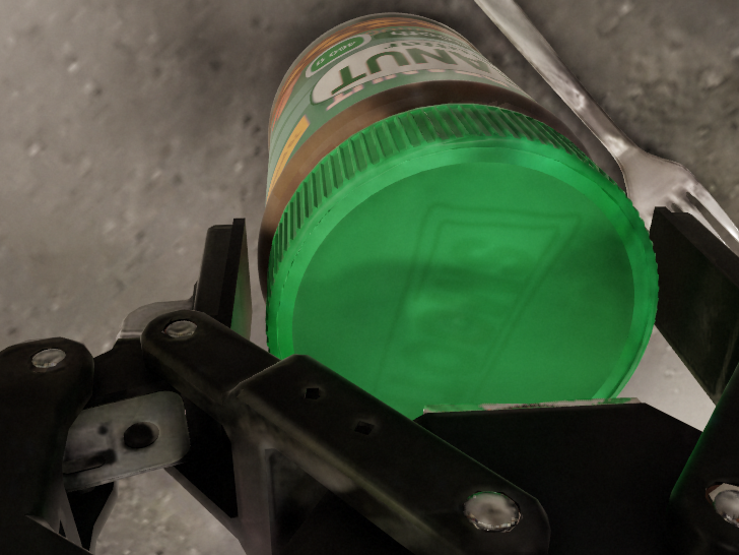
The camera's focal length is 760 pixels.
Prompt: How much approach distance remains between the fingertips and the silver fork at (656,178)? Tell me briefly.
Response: It's 8.2 cm.

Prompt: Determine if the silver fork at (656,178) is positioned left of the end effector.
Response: Nope

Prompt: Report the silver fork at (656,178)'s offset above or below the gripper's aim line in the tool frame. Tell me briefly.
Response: It's 2.2 cm down.

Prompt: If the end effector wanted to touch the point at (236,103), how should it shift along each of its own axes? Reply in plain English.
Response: Estimate: 5.0 cm to the left, 0.6 cm up and 8.6 cm forward.

